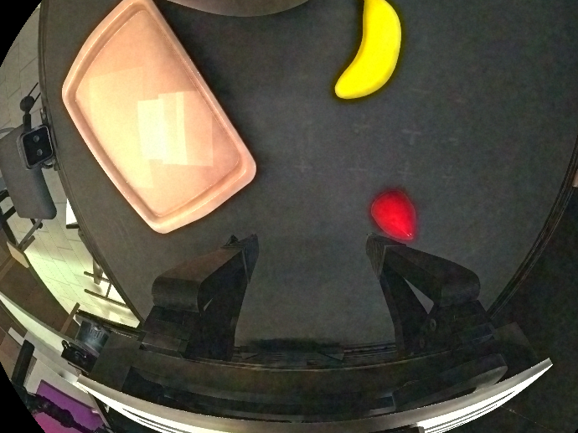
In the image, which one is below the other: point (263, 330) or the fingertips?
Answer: Point (263, 330).
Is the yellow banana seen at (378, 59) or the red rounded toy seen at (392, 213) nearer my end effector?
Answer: The red rounded toy.
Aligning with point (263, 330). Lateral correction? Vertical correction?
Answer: Left: 76 millimetres; down: 261 millimetres.
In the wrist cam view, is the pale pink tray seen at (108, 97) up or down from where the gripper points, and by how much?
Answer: Up: 109 millimetres.
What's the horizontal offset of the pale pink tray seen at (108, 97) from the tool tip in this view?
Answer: Left: 195 millimetres.
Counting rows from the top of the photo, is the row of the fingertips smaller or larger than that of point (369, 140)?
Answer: Larger.
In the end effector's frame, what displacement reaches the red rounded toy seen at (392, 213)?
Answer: Right: 73 millimetres; down: 14 millimetres; forward: 51 millimetres.
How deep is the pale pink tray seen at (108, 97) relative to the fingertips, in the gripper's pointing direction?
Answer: 73 millimetres.
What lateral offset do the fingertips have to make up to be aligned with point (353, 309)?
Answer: Right: 66 millimetres.
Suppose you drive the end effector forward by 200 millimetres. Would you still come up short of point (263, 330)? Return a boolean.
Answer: False
